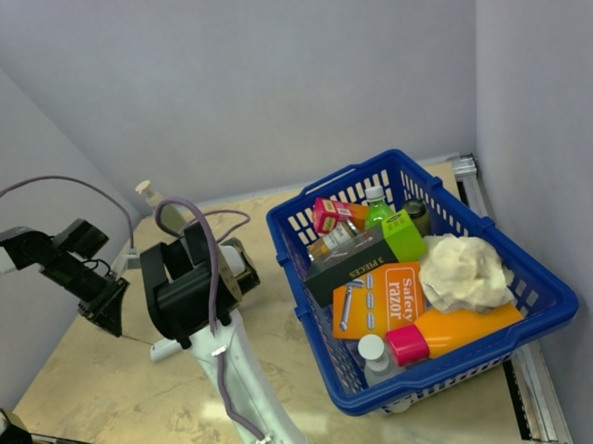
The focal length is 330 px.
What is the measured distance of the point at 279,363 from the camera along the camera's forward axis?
0.639m

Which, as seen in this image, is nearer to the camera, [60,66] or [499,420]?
[499,420]

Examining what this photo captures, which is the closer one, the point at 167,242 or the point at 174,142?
the point at 174,142

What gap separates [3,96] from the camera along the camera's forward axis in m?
0.928

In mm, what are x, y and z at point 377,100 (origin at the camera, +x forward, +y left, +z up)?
(808, -201, 302)

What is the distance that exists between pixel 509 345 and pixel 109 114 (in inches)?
43.73

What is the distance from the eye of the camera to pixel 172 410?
655 mm

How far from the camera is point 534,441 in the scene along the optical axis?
0.440 metres

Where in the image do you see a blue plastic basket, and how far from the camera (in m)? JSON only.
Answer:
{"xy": [545, 314], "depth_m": 0.340}

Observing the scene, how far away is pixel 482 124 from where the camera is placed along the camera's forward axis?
73.7 cm

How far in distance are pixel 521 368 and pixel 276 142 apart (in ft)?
2.493

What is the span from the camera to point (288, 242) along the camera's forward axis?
63.5 centimetres

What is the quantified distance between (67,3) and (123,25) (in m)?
0.133

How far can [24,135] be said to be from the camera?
3.163ft

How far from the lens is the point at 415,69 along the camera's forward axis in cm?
74.1

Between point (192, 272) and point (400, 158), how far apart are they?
1.422 ft

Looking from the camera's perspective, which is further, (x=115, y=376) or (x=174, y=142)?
(x=174, y=142)

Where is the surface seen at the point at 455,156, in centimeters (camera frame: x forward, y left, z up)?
(87.6, -42.7, 17.8)
